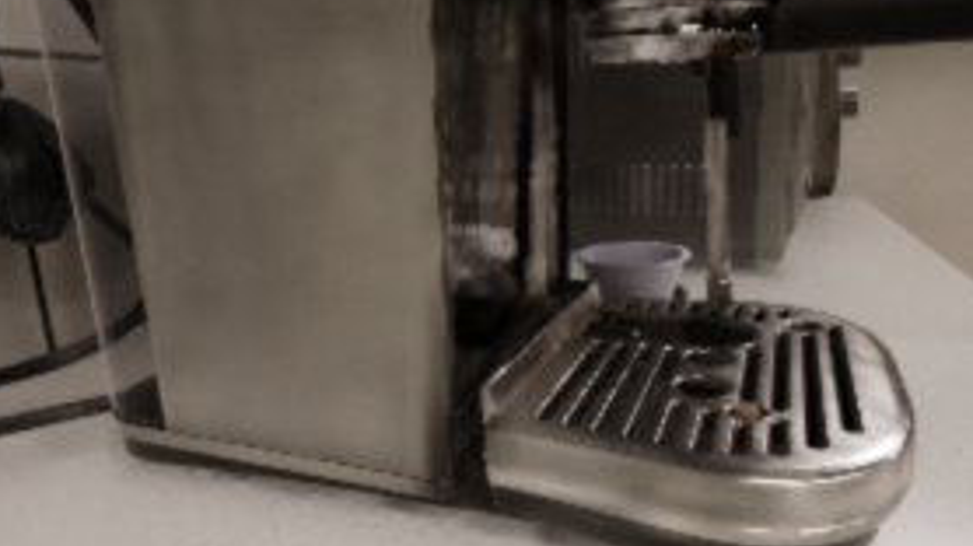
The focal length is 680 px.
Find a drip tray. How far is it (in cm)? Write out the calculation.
Pixel: (768, 474)
Edges: (483, 406), (913, 459)
Size in the image = sqrt((913 - 483)^2 + (459 - 406)^2) = 433 px
Physical size ≈ 13.7 cm
Distance = focal length * physical size / size in the image = 680 * 13.7 / 433 = 21.5 cm
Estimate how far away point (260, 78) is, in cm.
23.3
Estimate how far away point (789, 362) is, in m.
0.278
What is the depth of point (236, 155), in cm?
24.6
